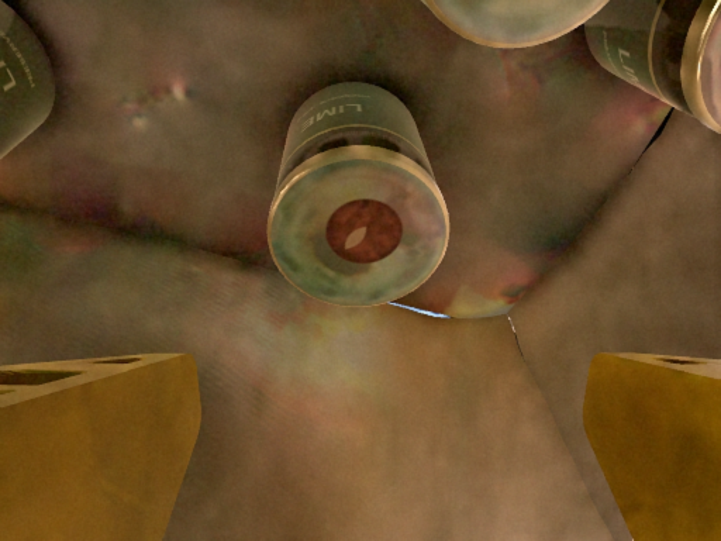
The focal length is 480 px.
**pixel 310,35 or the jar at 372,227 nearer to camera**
the jar at 372,227

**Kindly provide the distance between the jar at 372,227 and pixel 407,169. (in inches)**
0.7 in

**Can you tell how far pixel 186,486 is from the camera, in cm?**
13.6 cm

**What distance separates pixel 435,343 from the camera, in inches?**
8.5 in

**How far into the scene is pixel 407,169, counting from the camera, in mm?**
117 mm

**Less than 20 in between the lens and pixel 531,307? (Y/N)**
Y

